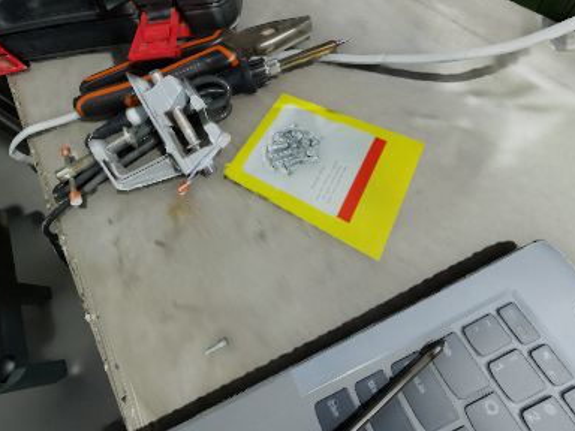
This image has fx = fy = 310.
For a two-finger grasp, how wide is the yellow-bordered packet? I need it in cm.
It's about 11.0 cm across.

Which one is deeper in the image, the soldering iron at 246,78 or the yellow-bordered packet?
It's the soldering iron.

